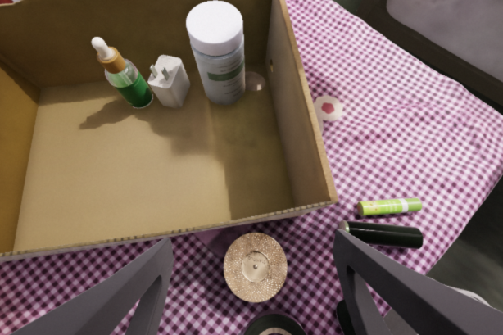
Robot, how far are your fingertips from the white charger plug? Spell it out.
Two hundred five millimetres
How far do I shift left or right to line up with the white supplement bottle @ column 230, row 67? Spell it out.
Left: eighteen millimetres
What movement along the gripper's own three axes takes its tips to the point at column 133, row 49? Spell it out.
Left: one hundred twenty-eight millimetres, up: eighty-six millimetres, forward: two hundred eight millimetres
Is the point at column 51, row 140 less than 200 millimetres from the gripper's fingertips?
No
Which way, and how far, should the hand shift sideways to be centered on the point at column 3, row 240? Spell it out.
Left: two hundred thirty-six millimetres
